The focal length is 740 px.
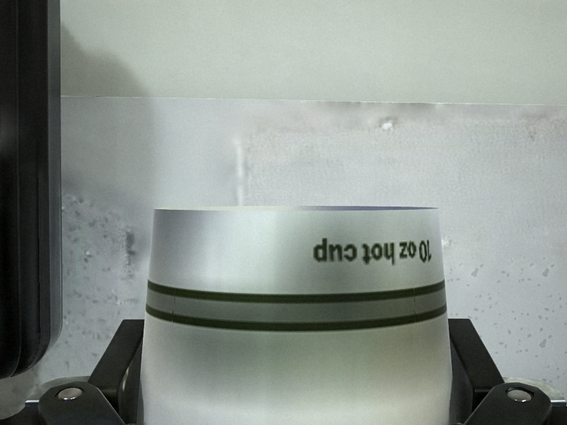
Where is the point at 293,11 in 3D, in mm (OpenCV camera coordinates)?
(11, -214, 792)

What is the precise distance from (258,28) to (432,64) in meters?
0.19

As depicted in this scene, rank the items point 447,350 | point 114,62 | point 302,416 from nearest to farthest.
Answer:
1. point 302,416
2. point 447,350
3. point 114,62

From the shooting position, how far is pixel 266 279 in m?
0.14

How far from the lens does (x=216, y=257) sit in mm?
143

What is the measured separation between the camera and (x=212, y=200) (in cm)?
79.7

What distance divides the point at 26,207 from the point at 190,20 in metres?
0.28

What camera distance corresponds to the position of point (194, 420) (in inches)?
5.66

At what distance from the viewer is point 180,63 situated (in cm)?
79.1

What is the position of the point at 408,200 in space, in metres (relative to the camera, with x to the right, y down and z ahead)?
(0.136, -0.013, 0.808)

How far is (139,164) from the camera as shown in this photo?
790mm

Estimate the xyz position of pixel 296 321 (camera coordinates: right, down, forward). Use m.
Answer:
(0.002, 0.020, 0.139)

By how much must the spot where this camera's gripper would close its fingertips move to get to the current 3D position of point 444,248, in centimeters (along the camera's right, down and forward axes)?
(17.3, 0.5, 61.6)

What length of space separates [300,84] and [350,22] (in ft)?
0.28

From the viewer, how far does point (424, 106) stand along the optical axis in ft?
2.63

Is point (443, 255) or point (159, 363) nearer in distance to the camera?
point (159, 363)

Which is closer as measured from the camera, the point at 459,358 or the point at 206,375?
the point at 206,375

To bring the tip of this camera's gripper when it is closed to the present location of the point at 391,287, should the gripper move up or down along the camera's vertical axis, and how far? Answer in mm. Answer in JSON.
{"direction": "up", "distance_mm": 20}

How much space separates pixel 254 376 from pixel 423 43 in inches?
28.10

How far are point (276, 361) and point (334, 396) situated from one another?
0.01m

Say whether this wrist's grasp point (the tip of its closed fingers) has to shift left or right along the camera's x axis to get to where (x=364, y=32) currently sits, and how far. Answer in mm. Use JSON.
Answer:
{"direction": "right", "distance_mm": 84}

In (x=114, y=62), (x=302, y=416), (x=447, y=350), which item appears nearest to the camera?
(x=302, y=416)

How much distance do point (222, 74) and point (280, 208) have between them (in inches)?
24.03

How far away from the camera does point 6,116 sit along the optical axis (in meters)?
0.61

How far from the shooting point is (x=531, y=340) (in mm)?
826

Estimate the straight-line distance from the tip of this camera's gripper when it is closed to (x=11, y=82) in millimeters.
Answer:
489

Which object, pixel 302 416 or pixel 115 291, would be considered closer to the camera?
pixel 302 416
